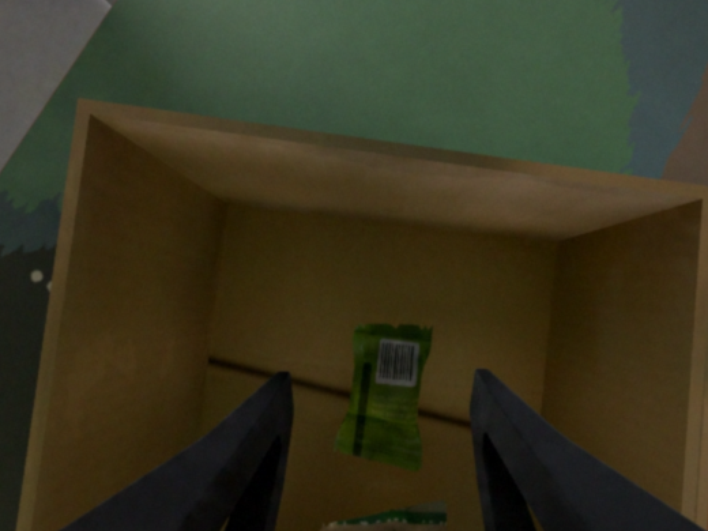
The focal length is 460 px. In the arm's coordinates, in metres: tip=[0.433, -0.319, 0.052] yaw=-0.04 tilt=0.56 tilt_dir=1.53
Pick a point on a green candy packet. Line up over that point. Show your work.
Green candy packet: pixel (376, 424)
Going straight down, the gripper lands at: (381, 353)
Offset right in the picture ≈ -0.001 m
Offset up in the picture ≈ -0.027 m
Picture right, in the arm's axes = (cos(yaw), sin(yaw)) = (cos(-0.04), sin(-0.04)) = (0.999, -0.040)
Picture up, in the arm's axes = (-sin(yaw), cos(yaw)) = (0.040, 0.999)
Move = offset right * picture right + offset up * picture up = -0.001 * (0.999, -0.040) + (-0.027) * (0.040, 0.999) = (-0.002, -0.027) m
Goal = tip + move = (0.433, -0.319) + (-0.002, -0.027) = (0.431, -0.346) m
Distance to move = sqrt((-0.002)^2 + (-0.027)^2) = 0.027 m
Lined up before the move (within 0.02 m)? 0.027 >= 0.02, so no
